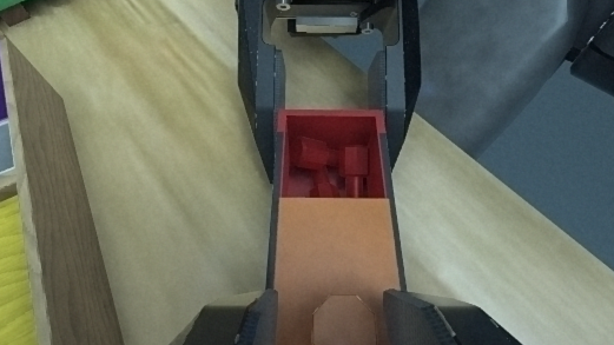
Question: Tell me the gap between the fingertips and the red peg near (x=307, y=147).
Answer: Measured from the fingertips, the red peg near (x=307, y=147) is 57 mm away.

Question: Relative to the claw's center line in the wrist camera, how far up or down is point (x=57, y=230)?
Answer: On the wrist cam picture, point (x=57, y=230) is away from where the fingers aim, vertically, by 9 mm up.

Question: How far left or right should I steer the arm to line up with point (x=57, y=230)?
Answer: Relative to the jaws, the side-to-side position of point (x=57, y=230) is 81 mm left.

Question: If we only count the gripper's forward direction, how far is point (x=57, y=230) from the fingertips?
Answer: Looking down the gripper's axis, the fingertips are behind point (x=57, y=230) by 23 mm.

